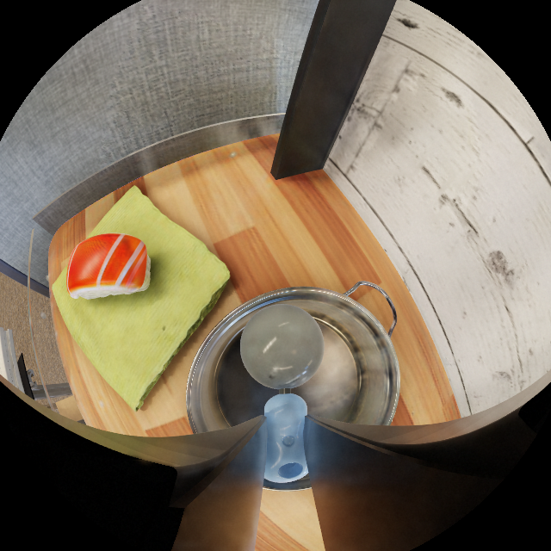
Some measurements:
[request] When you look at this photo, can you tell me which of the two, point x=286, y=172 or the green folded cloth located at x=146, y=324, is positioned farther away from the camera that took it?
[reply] Point x=286, y=172
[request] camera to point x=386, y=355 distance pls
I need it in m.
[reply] 0.090 m
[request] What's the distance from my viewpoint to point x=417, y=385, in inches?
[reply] 4.3 in
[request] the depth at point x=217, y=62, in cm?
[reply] 10.3 cm
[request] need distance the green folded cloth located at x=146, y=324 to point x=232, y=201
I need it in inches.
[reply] 3.7 in
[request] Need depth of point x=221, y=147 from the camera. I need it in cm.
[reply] 15.3 cm
